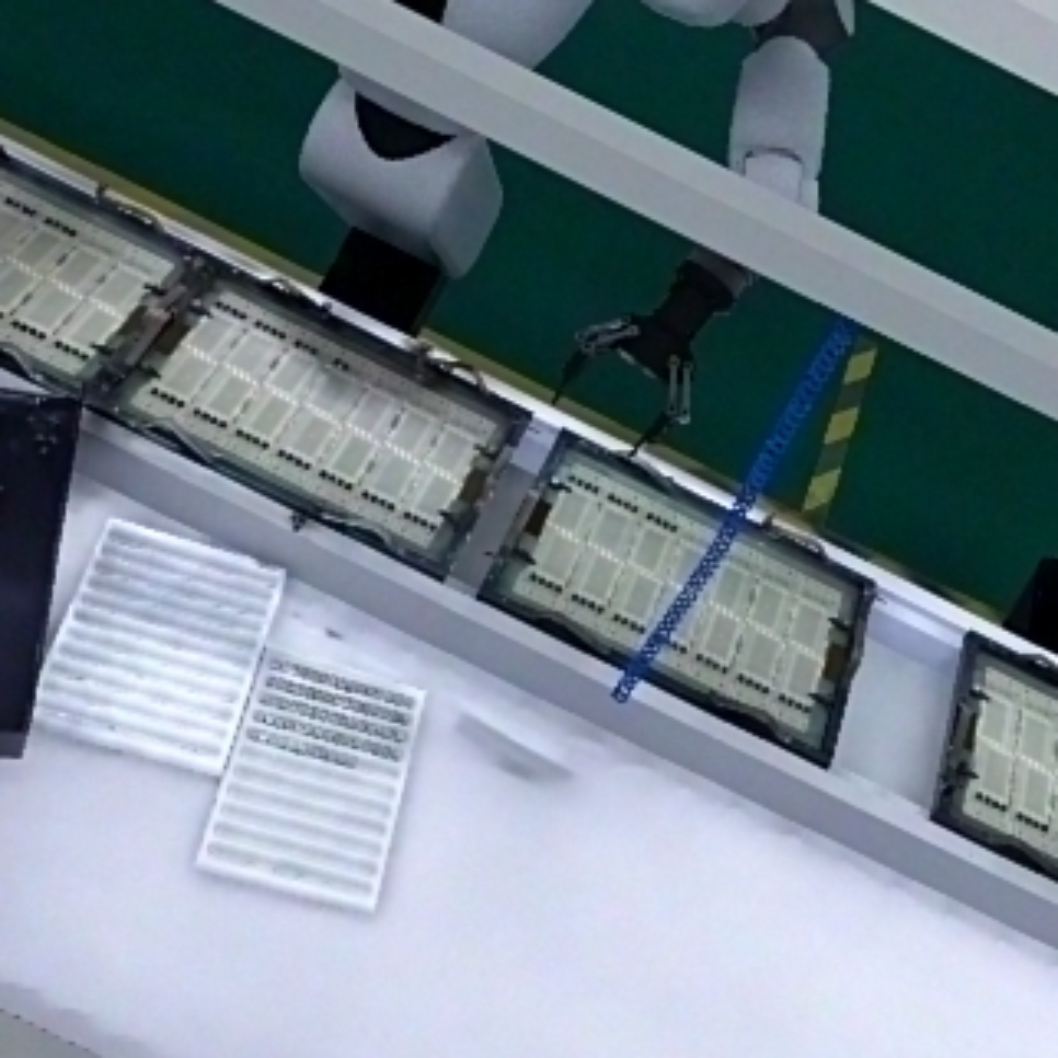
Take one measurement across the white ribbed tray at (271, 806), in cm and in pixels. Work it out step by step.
Actual size ≈ 14.8 cm
Edge pixels: (230, 756), (400, 803)
Size in pixels = √((400 - 230)² + (803 - 756)²) = 176 px
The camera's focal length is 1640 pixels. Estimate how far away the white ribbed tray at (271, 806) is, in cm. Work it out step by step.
Depth = focal length × actual size / size in pixels = 1640 × 14.8 / 176 = 137.9 cm
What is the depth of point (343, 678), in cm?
145.7
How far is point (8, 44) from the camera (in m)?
2.90
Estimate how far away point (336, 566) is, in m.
1.50
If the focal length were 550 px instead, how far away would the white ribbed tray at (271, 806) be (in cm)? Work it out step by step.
Depth = focal length × actual size / size in pixels = 550 × 14.8 / 176 = 46.2 cm
